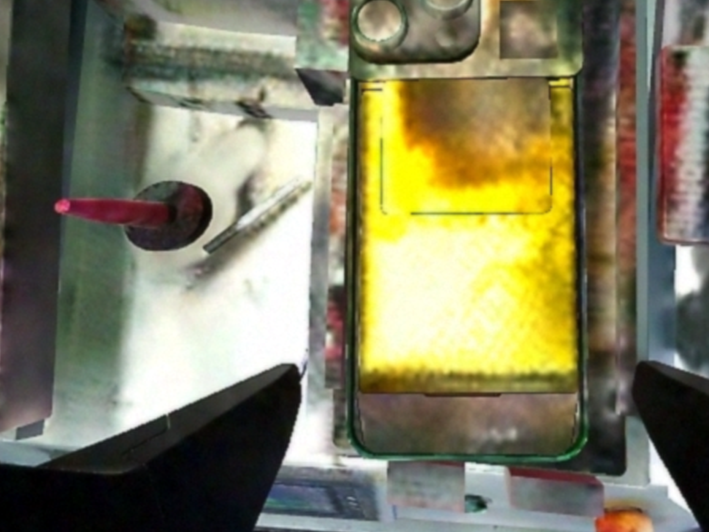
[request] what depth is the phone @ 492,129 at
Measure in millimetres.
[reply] 128
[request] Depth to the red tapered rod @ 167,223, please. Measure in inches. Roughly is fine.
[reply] 9
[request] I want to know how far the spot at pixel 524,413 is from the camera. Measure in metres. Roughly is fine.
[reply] 0.11
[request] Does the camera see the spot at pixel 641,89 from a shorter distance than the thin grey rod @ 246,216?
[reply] yes
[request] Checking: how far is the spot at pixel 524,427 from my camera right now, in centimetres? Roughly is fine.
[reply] 11
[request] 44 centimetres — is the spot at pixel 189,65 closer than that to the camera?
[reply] yes
